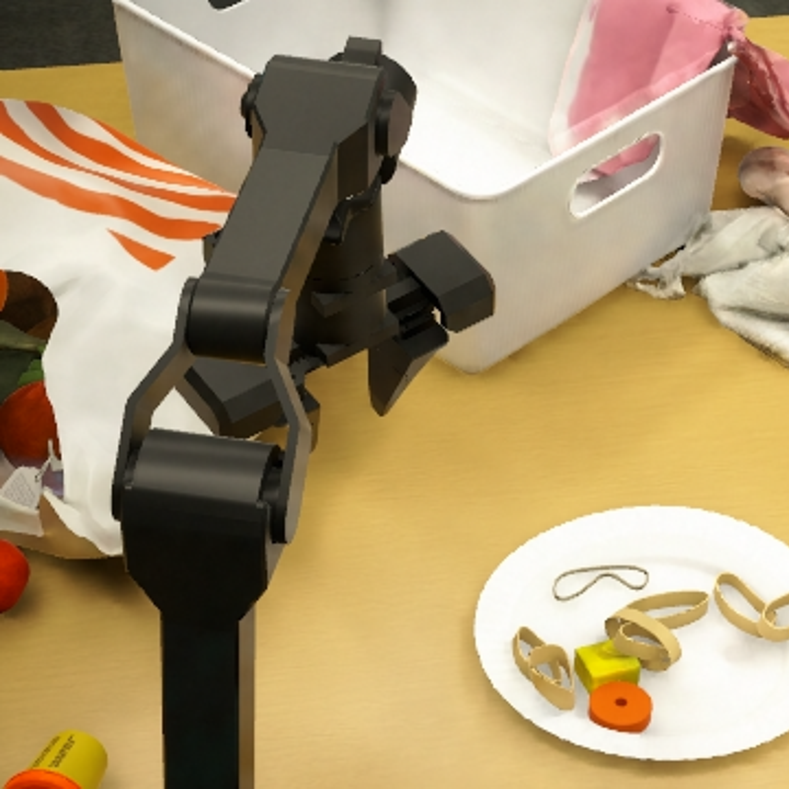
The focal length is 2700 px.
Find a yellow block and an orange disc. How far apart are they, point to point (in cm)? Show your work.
Yellow block: at (605, 667), depth: about 162.4 cm
Orange disc: at (619, 700), depth: about 161.4 cm
Offset in the image plane: about 2.0 cm
Depth offset = 162.4 - 161.4 = 1.0 cm
Distance = sqrt(offset in the image plane^2 + depth offset^2) = sqrt(2.0^2 + 1.0^2) = 2.2 cm
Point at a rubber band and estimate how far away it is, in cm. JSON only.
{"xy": [761, 603], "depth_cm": 169.1}
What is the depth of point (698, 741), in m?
1.587
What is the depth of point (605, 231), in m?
1.889
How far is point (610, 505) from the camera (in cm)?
177.3
